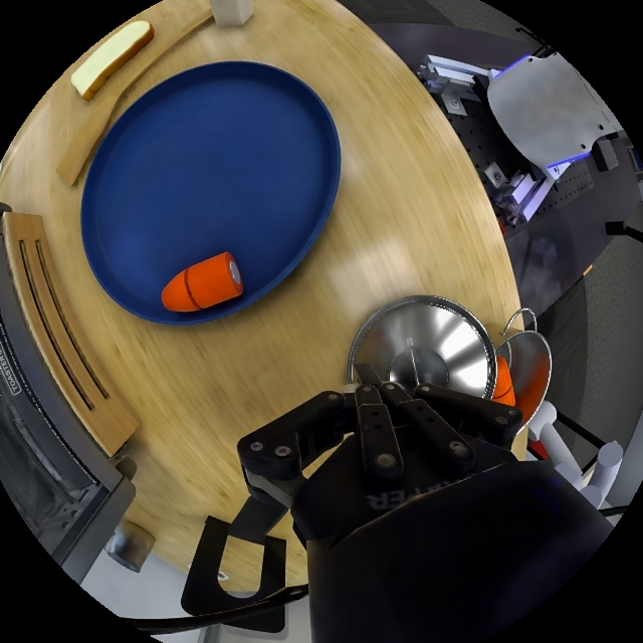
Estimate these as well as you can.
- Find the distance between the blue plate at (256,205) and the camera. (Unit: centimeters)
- Approximately 17.1 cm
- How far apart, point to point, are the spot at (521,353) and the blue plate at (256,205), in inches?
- Approximately 11.7 in
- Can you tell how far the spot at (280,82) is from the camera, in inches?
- Approximately 5.6 in
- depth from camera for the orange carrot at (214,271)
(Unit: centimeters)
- Approximately 14.9 cm
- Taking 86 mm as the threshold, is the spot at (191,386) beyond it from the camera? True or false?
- True
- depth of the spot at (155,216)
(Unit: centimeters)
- Approximately 16.4 cm
